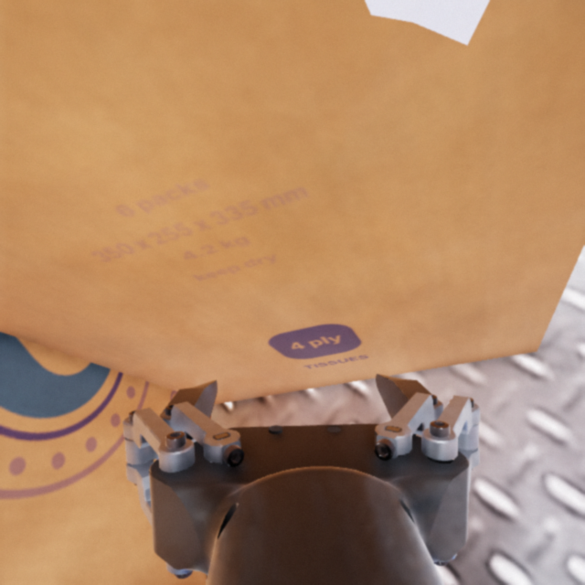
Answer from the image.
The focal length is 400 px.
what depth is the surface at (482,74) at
9.2 centimeters
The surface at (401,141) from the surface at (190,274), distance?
9.5 centimeters
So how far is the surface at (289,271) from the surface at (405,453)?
8.0 centimeters
